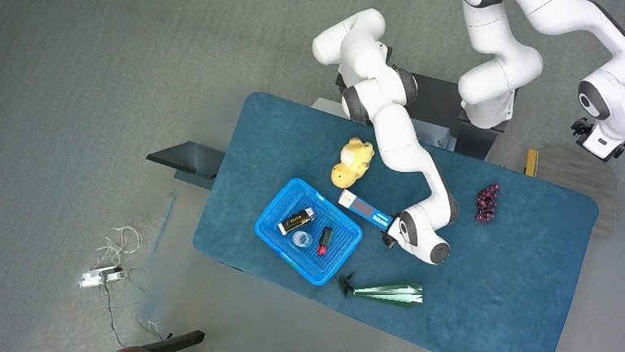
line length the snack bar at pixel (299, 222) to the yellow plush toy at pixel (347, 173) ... 0.26 meters
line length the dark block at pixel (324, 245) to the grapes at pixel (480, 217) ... 0.57 meters
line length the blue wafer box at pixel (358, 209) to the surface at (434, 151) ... 0.38 meters
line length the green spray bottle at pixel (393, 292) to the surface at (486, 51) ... 0.86 meters
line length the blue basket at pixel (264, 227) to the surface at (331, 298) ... 0.37 meters
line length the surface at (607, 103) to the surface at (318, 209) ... 1.04 meters
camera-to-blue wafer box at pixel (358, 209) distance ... 1.73 meters
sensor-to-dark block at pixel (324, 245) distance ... 1.83 meters
